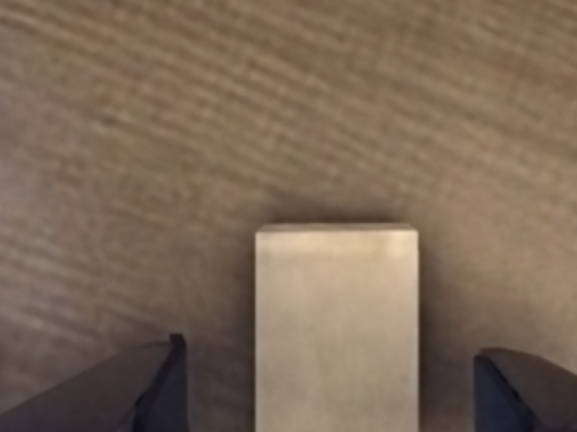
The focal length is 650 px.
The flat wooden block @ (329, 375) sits 12.0 cm from the camera.
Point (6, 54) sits 13.4 cm from the camera.
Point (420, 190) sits 13.1 cm from the camera.
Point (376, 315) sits 11.9 cm from the camera.
